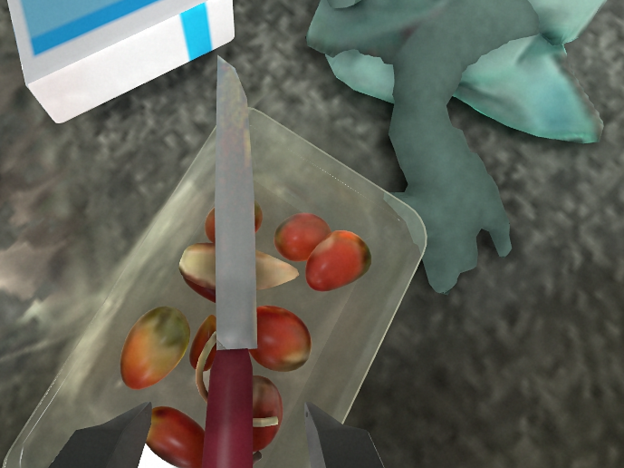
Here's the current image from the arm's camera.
> How wide is the orange-red oval fruit at pixel x=143, y=370 where the fingers would close on it in centimeters? Round it. Return JSON.
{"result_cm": 2}
> Depth reading at the orange-red oval fruit at pixel x=143, y=370 in centimeters? Round it. Return JSON.
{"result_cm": 17}
> Looking at this photo, what's the depth of the red handled knife in centimeters? Round it. Return JSON.
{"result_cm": 15}
> I need the length of the orange-red oval fruit at pixel x=143, y=370. Measure in centimeters. Round it. Return JSON.
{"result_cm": 3}
